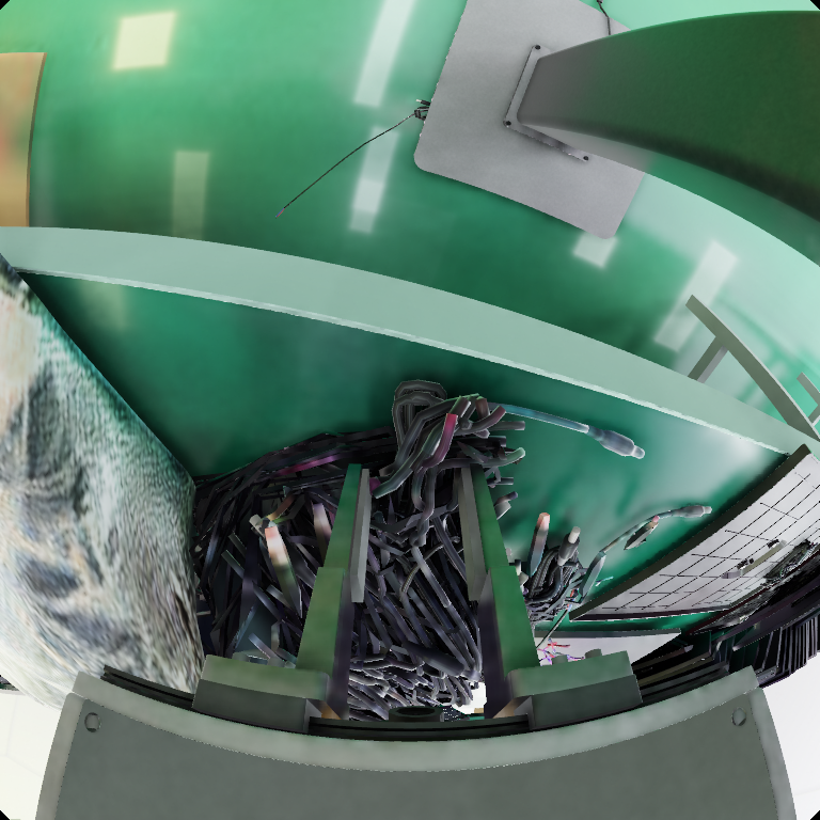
Does reaching the spot at (703, 432) mean moving the hand left or right? Use a full sentence.
Answer:
To grasp the spot at (703, 432), the jaws have to slide right.
how far left-right is the gridded panel seen at (765, 534) relative to the hand
In inches, please. Use a full sentence.
Answer:
In the left-right direction, the gridded panel seen at (765, 534) is displaced from the claw by 12.4in to the right.
The spot at (300, 273) is to the right of the end effector, true? (yes/no)
Answer:
no
How much do the fingers need to go left or right to get in line with the spot at (389, 454)? In inches, please. Use a full sentence.
Answer:
To line the gripper up with the spot at (389, 454), it needs to move 0.4in to the left.
What advance is still needed to bring the fingertips level with the gridded panel seen at (765, 534)? In inches, please. Use a full sentence.
Answer:
The gridded panel seen at (765, 534) lies ahead of the gripper tips, along the gripper axis, by 1.4in.
